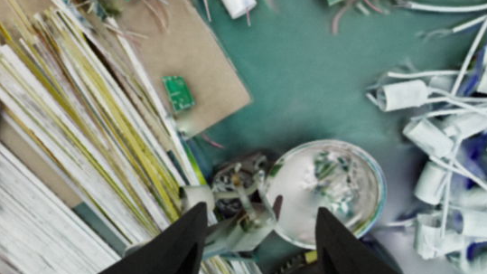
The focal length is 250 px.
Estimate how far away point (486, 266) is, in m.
0.321
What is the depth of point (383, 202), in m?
0.271
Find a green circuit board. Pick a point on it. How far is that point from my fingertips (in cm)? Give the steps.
Where the fingertips would meet: pixel (262, 217), depth ≈ 10.6 cm
Green circuit board: pixel (177, 93), depth ≈ 25.9 cm
Ahead = object depth − fingertip depth = 25.9 − 10.6 = 15.3 cm
Right of the fingertips ≈ -9.3 cm
Down from the fingertips ≈ -6.7 cm
Total distance = √(ahead² + right² + down²) = √(15.3² + (-9.3)² + (-6.7)²) = 19.1 cm
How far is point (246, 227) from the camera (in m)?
0.241
